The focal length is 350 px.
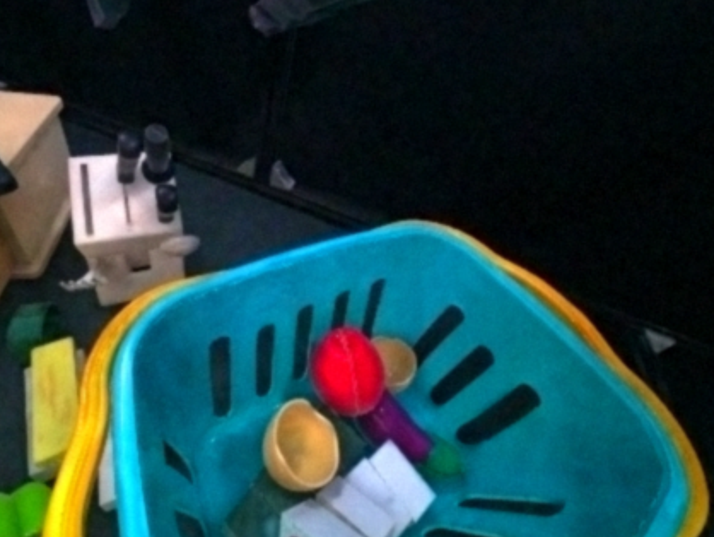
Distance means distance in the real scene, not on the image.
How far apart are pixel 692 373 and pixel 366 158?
39.4 centimetres

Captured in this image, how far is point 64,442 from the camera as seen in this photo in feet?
0.640

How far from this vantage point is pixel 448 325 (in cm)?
39.6

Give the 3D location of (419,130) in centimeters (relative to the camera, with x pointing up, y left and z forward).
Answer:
(14.6, -5.6, 36.0)

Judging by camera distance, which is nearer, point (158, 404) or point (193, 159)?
point (158, 404)

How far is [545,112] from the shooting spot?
33.0 cm

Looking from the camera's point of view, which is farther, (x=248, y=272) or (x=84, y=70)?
(x=84, y=70)

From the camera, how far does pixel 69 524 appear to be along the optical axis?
0.113 metres

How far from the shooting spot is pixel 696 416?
1.393 ft

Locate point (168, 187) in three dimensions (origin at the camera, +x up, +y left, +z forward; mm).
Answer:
(49, 112, 179)

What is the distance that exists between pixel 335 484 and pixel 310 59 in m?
0.351

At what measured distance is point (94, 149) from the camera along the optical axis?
0.392 m

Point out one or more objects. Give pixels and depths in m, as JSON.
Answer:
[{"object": "white rectangular block", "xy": [342, 505], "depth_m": 0.213}, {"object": "hollow tan half shell", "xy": [311, 448], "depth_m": 0.233}, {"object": "teal basket", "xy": [610, 443], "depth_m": 0.232}]

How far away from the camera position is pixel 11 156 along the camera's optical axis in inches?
8.29

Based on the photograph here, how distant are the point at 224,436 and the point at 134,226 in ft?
0.535

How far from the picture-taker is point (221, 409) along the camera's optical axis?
27.0cm

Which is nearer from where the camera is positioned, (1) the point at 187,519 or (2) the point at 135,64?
(1) the point at 187,519

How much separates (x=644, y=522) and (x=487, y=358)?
19.9cm
